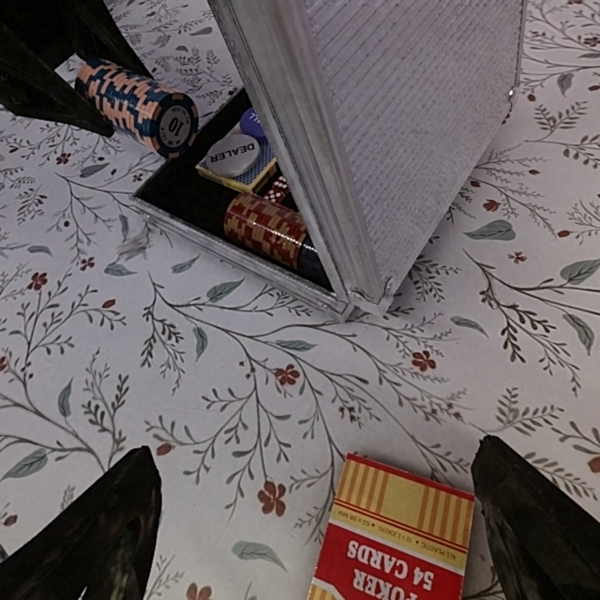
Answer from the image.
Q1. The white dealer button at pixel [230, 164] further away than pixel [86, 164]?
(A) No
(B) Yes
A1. A

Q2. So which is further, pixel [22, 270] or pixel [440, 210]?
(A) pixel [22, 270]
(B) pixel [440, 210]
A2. A

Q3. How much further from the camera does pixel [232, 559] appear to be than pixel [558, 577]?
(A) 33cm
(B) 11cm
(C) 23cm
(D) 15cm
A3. D

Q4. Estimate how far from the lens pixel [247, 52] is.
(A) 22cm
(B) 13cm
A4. B

